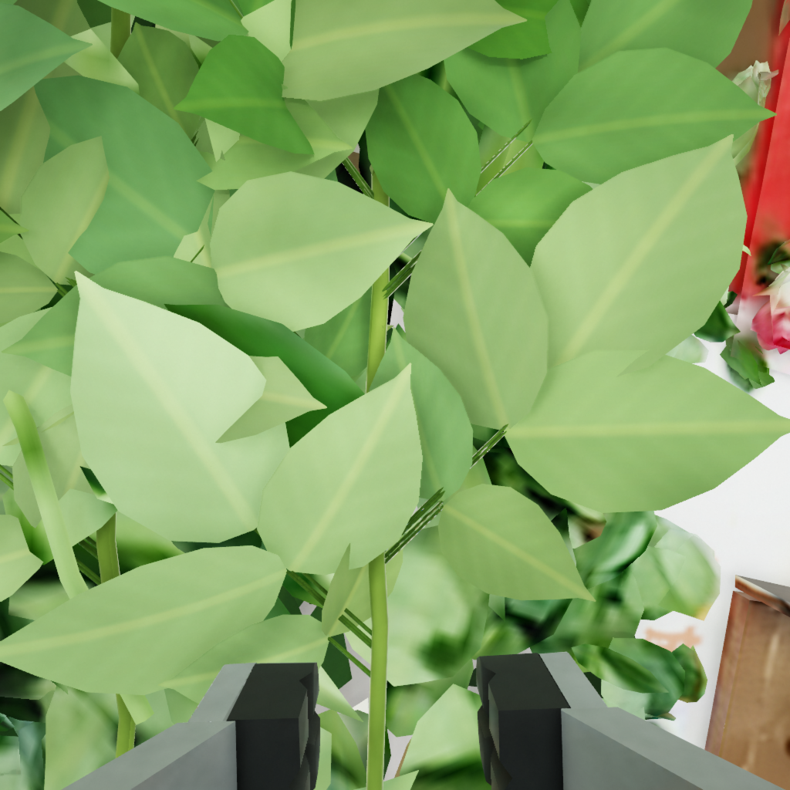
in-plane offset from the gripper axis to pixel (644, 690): 124 millimeters right, 94 millimeters down
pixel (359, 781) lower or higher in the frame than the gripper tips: lower
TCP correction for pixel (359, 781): 13 millimeters left, 98 millimeters down
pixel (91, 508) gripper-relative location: 66 millimeters left, 26 millimeters up, 26 millimeters forward
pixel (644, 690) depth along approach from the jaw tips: 162 millimeters
